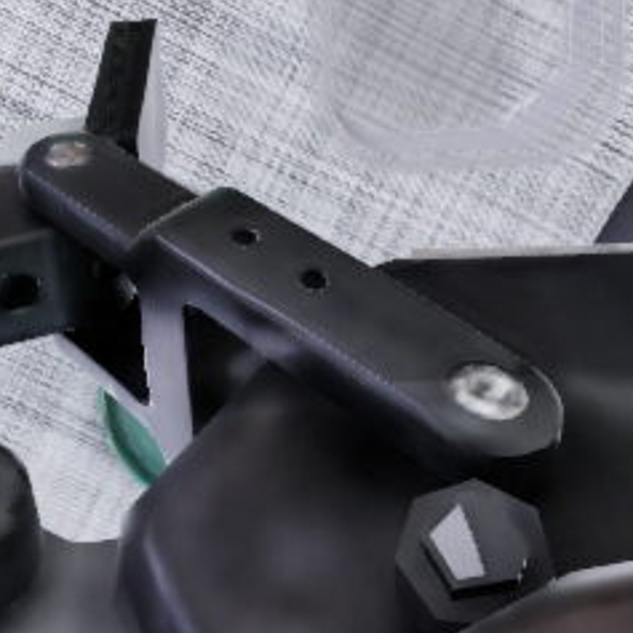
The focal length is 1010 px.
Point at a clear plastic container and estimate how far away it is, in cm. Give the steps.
Pixel: (431, 33)
Edge pixels: (307, 8), (627, 0)
Size in the image = sqrt((627 - 307)**2 + (8 - 0)**2) = 320 px
True size ~ 9.2 cm
Depth = focal length * true size / size in the image = 1010 * 9.2 / 320 = 29.0 cm
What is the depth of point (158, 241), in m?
0.10
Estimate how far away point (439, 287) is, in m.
0.10
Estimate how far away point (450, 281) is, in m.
0.10
